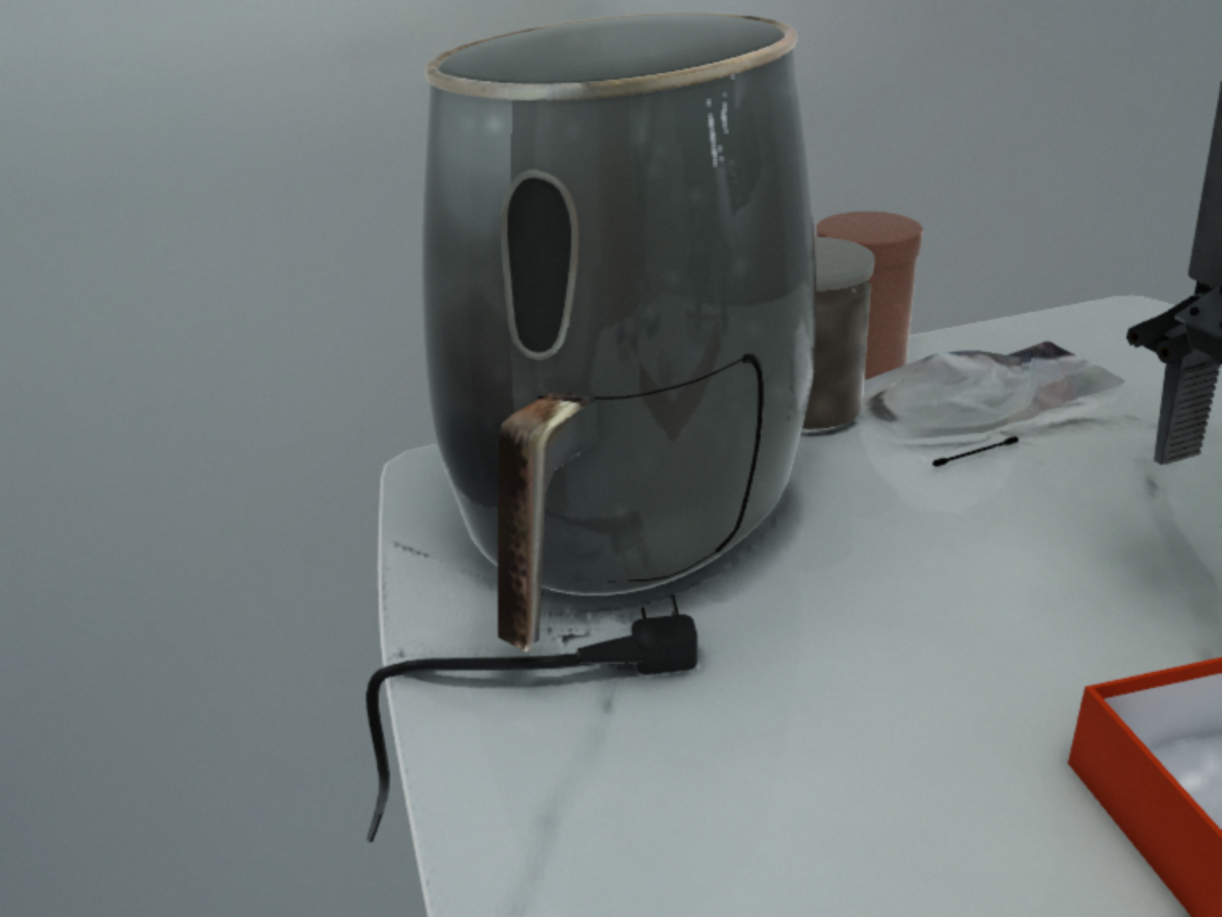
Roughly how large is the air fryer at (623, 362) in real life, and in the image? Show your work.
True size ≈ 31.1 cm
Opposite edges: (602, 17), (638, 590)
Size in pixels = sqrt((638 - 602)^2 + (590 - 17)^2) = 574 px
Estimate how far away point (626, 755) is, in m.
0.530
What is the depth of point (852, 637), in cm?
59.7
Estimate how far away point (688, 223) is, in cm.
52.5
